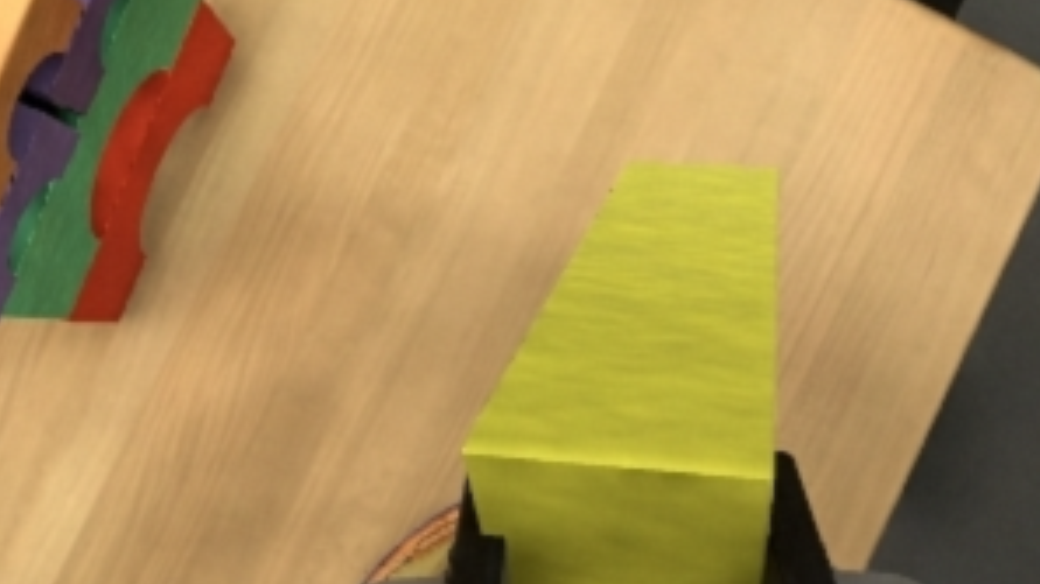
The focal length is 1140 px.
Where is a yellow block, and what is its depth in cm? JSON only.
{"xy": [611, 550], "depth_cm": 14.7}
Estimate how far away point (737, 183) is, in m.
0.260
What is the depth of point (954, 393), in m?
1.628
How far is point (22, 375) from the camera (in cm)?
54.3
